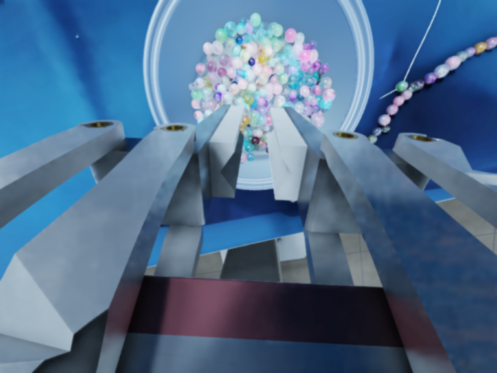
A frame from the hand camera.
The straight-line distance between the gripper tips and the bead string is 14.2 centimetres.
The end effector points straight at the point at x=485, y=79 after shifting 19.3 centimetres right and 1.9 centimetres up.
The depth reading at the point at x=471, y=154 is 18.9 centimetres.
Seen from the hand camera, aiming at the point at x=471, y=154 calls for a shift down.
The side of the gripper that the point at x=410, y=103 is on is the right.
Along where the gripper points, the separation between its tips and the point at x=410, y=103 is 8.4 centimetres.
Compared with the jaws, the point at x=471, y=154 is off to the right.
